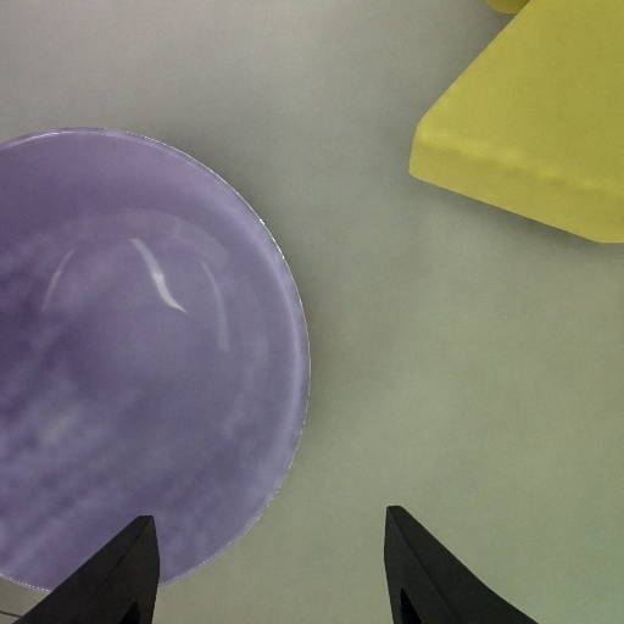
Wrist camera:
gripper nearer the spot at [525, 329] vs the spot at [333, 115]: The spot at [525, 329]
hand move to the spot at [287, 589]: 0.1in to the right, then 3.7in down, then 2.7in forward
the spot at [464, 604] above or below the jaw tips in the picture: Below
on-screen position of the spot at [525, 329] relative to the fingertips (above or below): Above
